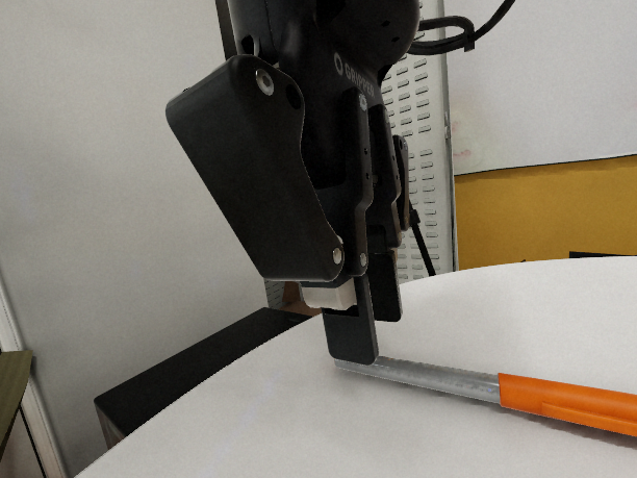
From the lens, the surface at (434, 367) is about 0.110 m away.
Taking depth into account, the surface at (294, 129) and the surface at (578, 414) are 0.128 m apart.
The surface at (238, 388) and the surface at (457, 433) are 0.102 m apart.
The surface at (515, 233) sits 1.116 m from the camera.
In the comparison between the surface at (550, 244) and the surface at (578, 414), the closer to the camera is the surface at (578, 414).
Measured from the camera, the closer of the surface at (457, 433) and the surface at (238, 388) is the surface at (457, 433).
